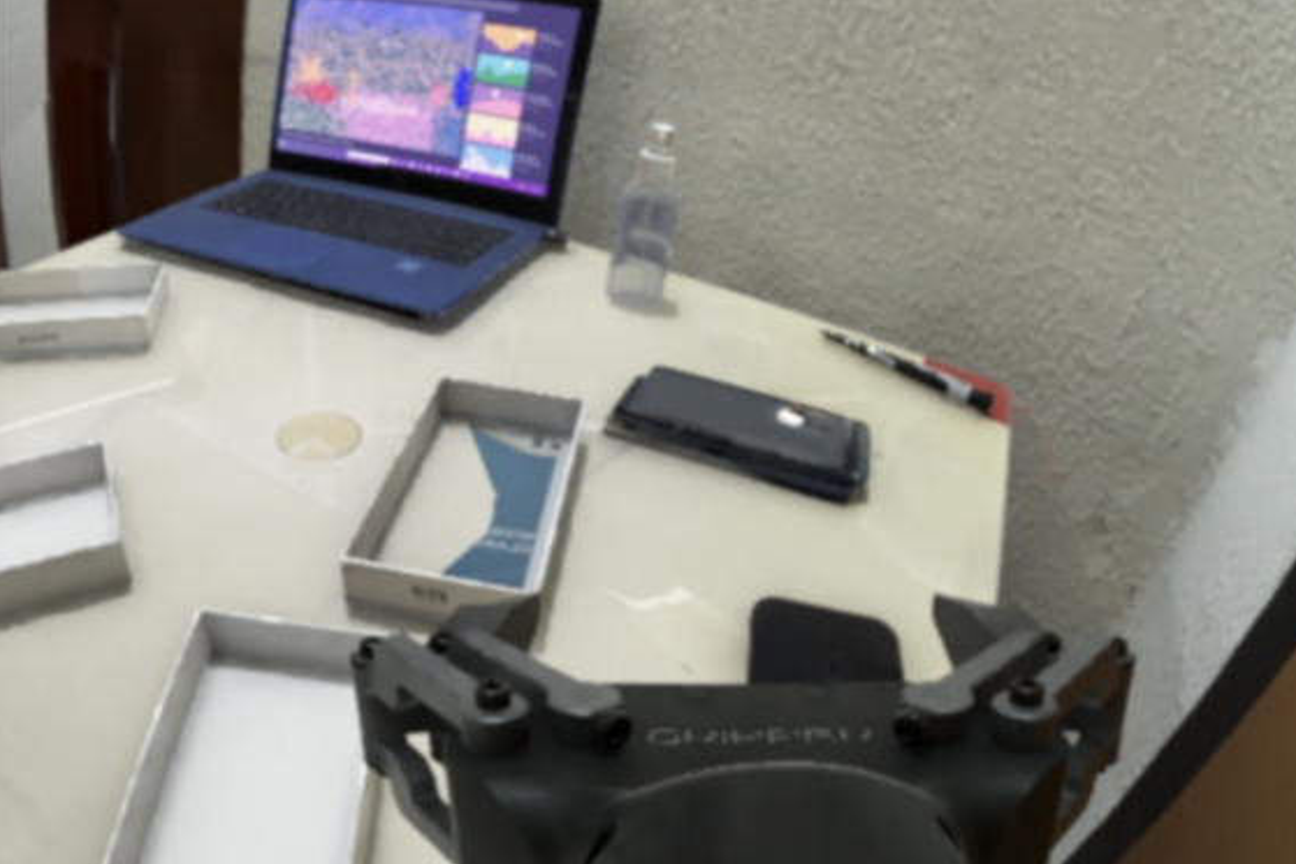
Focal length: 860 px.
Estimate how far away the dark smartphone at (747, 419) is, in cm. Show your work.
True size ~ 15.2 cm
Endpoints: (642, 386), (871, 458)
Apparent size = sqrt((871 - 642)**2 + (458 - 386)**2) = 240 px
Depth = focal length * true size / apparent size = 860 * 15.2 / 240 = 54.5 cm
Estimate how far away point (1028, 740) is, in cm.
11.2
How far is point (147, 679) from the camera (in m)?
0.301
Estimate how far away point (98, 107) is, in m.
1.269
